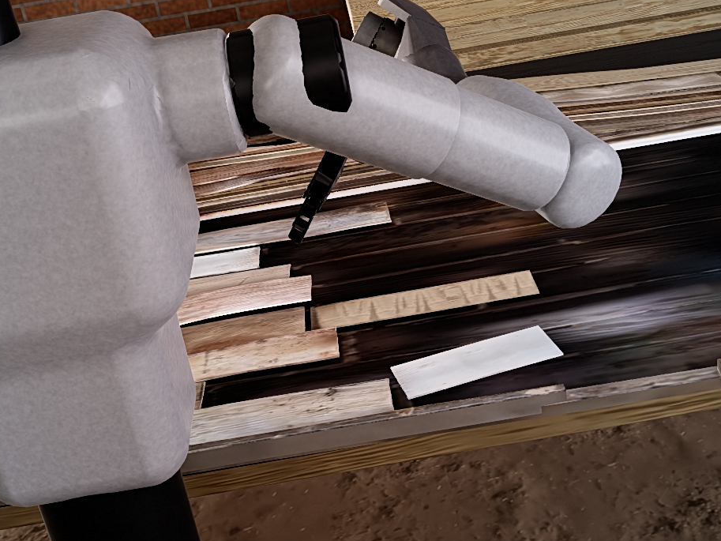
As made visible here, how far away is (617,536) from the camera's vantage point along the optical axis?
2171mm

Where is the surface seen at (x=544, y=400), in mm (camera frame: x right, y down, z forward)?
(196, 138, 1158)

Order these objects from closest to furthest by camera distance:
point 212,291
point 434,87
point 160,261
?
point 160,261 < point 434,87 < point 212,291

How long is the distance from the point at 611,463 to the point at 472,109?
164.6 centimetres

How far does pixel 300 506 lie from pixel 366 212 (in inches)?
37.91

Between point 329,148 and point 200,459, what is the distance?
1.444 feet

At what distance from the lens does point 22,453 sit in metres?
0.898

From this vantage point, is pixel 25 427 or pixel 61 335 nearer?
pixel 61 335

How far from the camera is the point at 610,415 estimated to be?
4.132 feet

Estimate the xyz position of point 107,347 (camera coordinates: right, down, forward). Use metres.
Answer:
(-0.197, 0.060, 0.852)

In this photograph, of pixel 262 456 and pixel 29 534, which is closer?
pixel 262 456

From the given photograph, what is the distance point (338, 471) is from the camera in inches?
49.96

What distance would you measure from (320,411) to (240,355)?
18.4 cm

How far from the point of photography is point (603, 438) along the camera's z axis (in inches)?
96.93

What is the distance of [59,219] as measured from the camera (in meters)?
0.784

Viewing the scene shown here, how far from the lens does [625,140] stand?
1.788 metres

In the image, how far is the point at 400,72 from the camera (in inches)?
34.12
